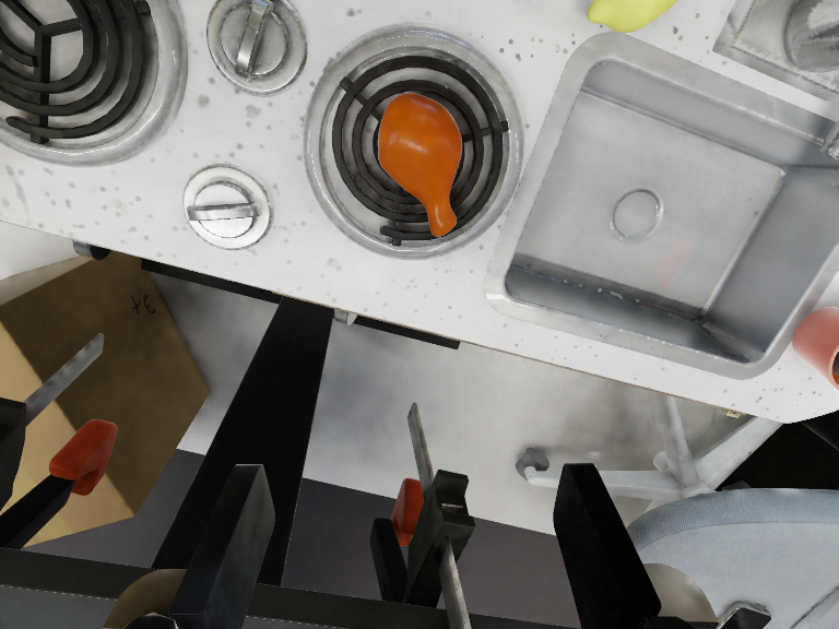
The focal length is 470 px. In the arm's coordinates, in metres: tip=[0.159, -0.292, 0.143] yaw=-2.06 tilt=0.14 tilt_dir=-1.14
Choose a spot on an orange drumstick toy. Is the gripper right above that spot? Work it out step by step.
Orange drumstick toy: at (426, 131)
Going straight down, the gripper lands at: (391, 260)
Gap right in the image ~ 0.019 m
Gap up in the image ~ 0.081 m
Image right, in the arm's axes = (cos(yaw), sin(yaw)) = (cos(-2.06), sin(-2.06)) = (-0.470, -0.883)
Image up, in the arm's axes = (-sin(yaw), cos(yaw)) = (0.883, -0.470)
Move = gap right * image right + gap up * image up = 0.019 * (-0.470, -0.883) + 0.081 * (0.883, -0.470) = (0.063, -0.055) m
Target = tip + move = (0.159, -0.292) + (0.063, -0.055) = (0.222, -0.347) m
Length of the move = sqrt(0.063**2 + (-0.055)**2) = 0.084 m
Lined up (within 0.02 m)? 0.084 >= 0.02, so no
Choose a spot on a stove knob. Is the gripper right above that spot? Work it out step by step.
Stove knob: at (231, 204)
Going straight down, the gripper lands at: (391, 260)
Gap right in the image ~ -0.095 m
Gap up in the image ~ 0.041 m
Image right, in the arm's axes = (cos(yaw), sin(yaw)) = (cos(-2.06), sin(-2.06)) = (-0.470, -0.883)
Image up, in the arm's axes = (-sin(yaw), cos(yaw)) = (0.883, -0.470)
Move = gap right * image right + gap up * image up = -0.095 * (-0.470, -0.883) + 0.041 * (0.883, -0.470) = (0.081, 0.065) m
Target = tip + move = (0.159, -0.292) + (0.081, 0.065) = (0.240, -0.227) m
Length of the move = sqrt(0.081**2 + 0.065**2) = 0.104 m
Lined up (within 0.02 m)? 0.104 >= 0.02, so no
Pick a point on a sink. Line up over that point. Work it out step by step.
Sink: at (663, 250)
Going straight down, the gripper lands at: (391, 260)
Gap right in the image ~ 0.235 m
Gap up in the image ~ -0.019 m (measured in the arm's xy plane; from this camera angle, the point appears above the landing spot)
Image right, in the arm's axes = (cos(yaw), sin(yaw)) = (cos(-2.06), sin(-2.06)) = (-0.470, -0.883)
Image up, in the arm's axes = (-sin(yaw), cos(yaw)) = (0.883, -0.470)
Move = gap right * image right + gap up * image up = 0.235 * (-0.470, -0.883) + (-0.019) * (0.883, -0.470) = (-0.127, -0.199) m
Target = tip + move = (0.159, -0.292) + (-0.127, -0.199) = (0.032, -0.491) m
Length of the move = sqrt((-0.127)**2 + (-0.199)**2) = 0.236 m
Lined up before the move (within 0.02 m)? 0.236 >= 0.02, so no
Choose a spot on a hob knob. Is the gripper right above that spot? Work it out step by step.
Hob knob: at (247, 48)
Going straight down, the gripper lands at: (391, 260)
Gap right in the image ~ -0.072 m
Gap up in the image ~ 0.121 m
Image right, in the arm's axes = (cos(yaw), sin(yaw)) = (cos(-2.06), sin(-2.06)) = (-0.470, -0.883)
Image up, in the arm's axes = (-sin(yaw), cos(yaw)) = (0.883, -0.470)
Move = gap right * image right + gap up * image up = -0.072 * (-0.470, -0.883) + 0.121 * (0.883, -0.470) = (0.141, 0.007) m
Target = tip + move = (0.159, -0.292) + (0.141, 0.007) = (0.300, -0.285) m
Length of the move = sqrt(0.141**2 + 0.007**2) = 0.141 m
Lined up (within 0.02 m)? 0.141 >= 0.02, so no
